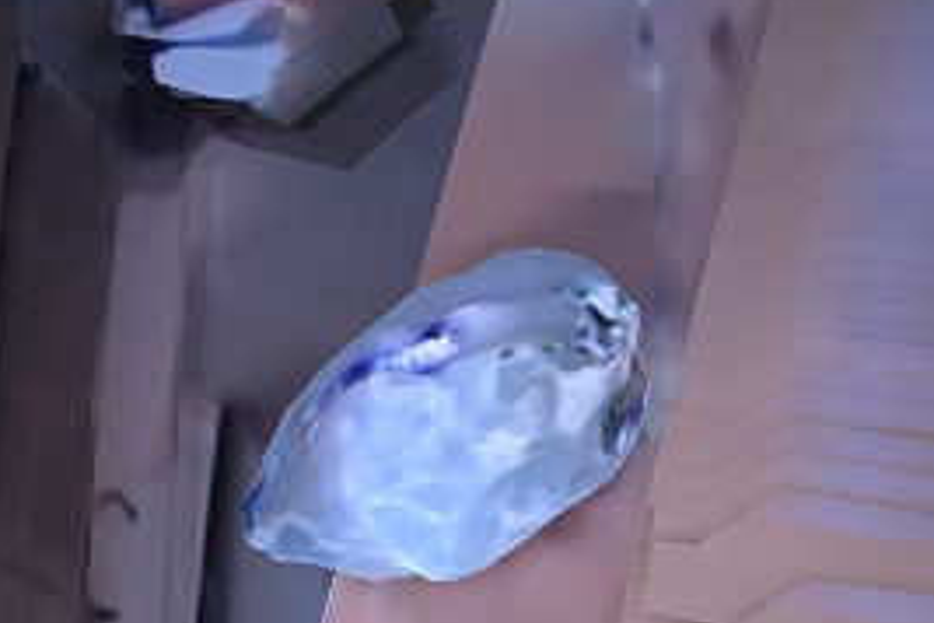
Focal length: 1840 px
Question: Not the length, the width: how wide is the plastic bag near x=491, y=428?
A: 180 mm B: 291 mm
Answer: A

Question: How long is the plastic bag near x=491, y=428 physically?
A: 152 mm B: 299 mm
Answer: B

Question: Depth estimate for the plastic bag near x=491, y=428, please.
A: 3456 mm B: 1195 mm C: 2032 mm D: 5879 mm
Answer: B

